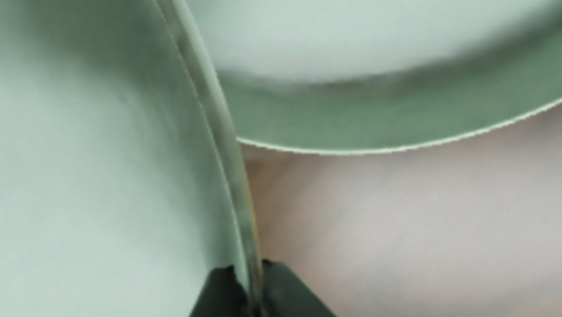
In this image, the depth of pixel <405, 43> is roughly 15.2 centimetres.
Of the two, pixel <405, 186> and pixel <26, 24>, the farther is pixel <405, 186>.
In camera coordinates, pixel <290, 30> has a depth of 15.5 centimetres.
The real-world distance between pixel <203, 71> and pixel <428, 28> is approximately 10.8 centimetres.
